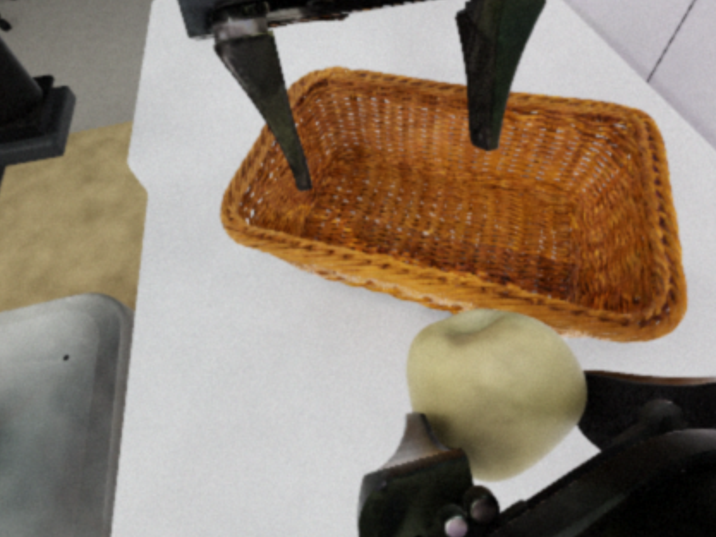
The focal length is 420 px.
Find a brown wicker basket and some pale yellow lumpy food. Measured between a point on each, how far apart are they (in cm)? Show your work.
Brown wicker basket: pixel (627, 256), depth ≈ 27.1 cm
Pale yellow lumpy food: pixel (476, 366), depth ≈ 12.7 cm
Gap in the image plane ≈ 14.0 cm
Depth gap = 27.1 - 12.7 = 14.4 cm
Distance = sqrt(gap in the image plane^2 + depth gap^2) = sqrt(14.0^2 + 14.4^2) = 20.1 cm
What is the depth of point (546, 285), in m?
0.32
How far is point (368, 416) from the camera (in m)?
0.29
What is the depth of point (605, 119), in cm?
32.3
